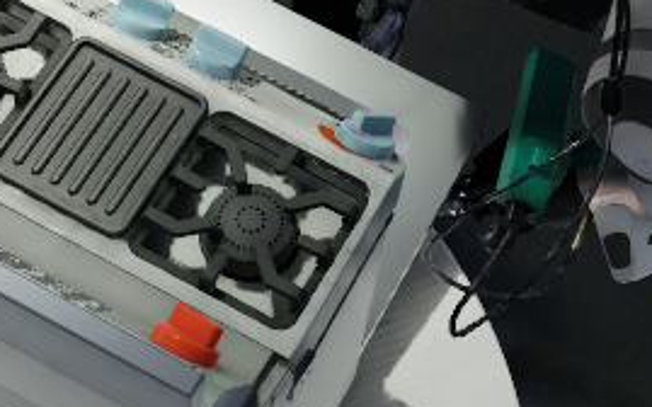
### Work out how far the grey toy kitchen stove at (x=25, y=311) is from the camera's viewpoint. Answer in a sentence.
Relative to the camera, the grey toy kitchen stove at (x=25, y=311) sits at a depth of 95.8 centimeters.

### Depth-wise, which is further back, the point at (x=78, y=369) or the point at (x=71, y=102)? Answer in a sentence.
Ranking the point at (x=78, y=369) and the point at (x=71, y=102) by depth, the farther comes out as the point at (x=71, y=102).

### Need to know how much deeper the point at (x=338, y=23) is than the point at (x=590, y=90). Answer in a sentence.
Seen from the camera, the point at (x=338, y=23) lies further off than the point at (x=590, y=90) by about 66.2 centimeters.

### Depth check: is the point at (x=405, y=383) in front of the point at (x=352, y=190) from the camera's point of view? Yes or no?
No

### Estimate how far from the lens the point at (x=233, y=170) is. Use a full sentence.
The distance from the camera to the point at (x=233, y=170) comes out to 116.2 centimeters.

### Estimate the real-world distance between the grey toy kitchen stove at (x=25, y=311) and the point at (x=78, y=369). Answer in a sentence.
The direct distance between the grey toy kitchen stove at (x=25, y=311) and the point at (x=78, y=369) works out to 5.8 centimeters.

